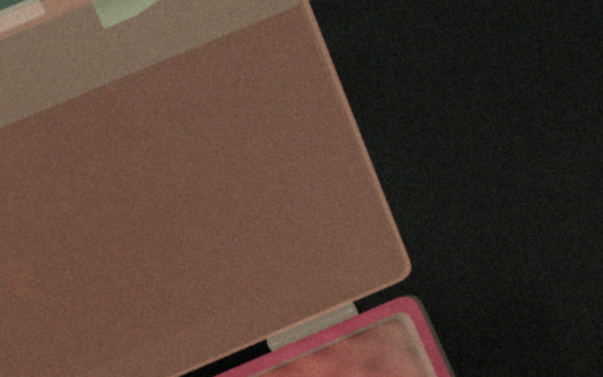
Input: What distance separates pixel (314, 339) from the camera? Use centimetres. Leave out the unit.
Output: 23.9
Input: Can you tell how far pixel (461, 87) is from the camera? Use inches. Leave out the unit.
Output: 12.4
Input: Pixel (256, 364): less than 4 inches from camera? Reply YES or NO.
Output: NO.
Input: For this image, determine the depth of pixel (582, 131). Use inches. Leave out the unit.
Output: 11.8
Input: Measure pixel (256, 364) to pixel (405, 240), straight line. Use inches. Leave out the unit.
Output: 2.8
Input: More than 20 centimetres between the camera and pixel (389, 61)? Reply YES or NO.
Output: YES.
